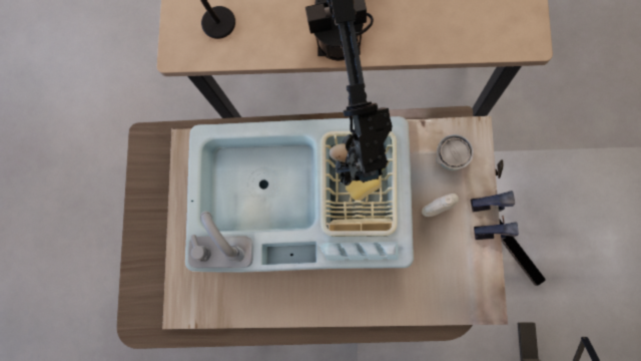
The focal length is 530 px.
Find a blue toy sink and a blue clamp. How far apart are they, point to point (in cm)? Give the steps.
Blue toy sink: pixel (240, 212), depth ≈ 99.1 cm
Blue clamp: pixel (479, 203), depth ≈ 96.3 cm
Gap in the image plane ≈ 43.4 cm
Depth gap = 99.1 - 96.3 = 2.8 cm
Total distance = √(gap in the image plane² + depth gap²) = √(43.4² + 2.8²) = 43.5 cm
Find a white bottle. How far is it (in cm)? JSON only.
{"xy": [444, 203], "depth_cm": 90.3}
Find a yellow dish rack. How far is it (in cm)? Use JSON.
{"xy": [357, 228], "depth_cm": 94.8}
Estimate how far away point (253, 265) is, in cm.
91.4
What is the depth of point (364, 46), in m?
1.083
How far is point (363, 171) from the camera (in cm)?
76.9
